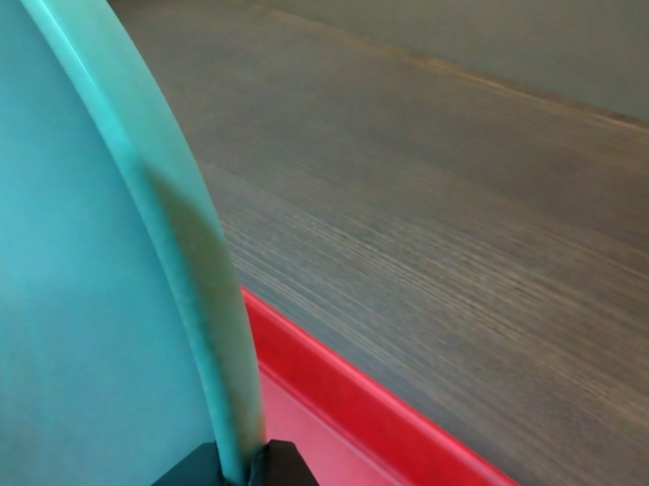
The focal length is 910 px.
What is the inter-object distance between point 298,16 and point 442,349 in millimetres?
453

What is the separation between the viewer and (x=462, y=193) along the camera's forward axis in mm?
451

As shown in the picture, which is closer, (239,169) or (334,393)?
(334,393)

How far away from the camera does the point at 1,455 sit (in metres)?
0.134

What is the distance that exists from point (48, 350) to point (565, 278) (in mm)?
291

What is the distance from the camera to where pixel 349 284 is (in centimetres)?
39.8

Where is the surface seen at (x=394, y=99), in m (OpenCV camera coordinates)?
(0.044, -0.089, 0.563)

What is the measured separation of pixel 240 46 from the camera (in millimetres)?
697

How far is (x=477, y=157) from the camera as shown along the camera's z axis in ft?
1.578

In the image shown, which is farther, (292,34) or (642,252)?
(292,34)

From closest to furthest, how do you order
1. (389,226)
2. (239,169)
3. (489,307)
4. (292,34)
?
1. (489,307)
2. (389,226)
3. (239,169)
4. (292,34)

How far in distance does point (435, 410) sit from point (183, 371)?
0.730 feet

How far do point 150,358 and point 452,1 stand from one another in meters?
0.504

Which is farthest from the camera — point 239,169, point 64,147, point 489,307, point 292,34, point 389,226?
point 292,34

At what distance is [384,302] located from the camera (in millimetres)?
383

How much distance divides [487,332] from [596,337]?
0.041 m

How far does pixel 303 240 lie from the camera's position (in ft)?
1.430

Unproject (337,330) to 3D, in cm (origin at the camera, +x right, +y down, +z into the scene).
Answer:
(0.5, 3.6, 37.1)

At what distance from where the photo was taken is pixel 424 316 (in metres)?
0.370

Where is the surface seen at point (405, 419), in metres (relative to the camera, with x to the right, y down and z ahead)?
(0.026, 0.057, 0.295)

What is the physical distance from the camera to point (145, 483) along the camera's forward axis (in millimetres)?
123

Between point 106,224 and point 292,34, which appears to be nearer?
point 106,224

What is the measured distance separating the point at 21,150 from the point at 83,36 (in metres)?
0.035
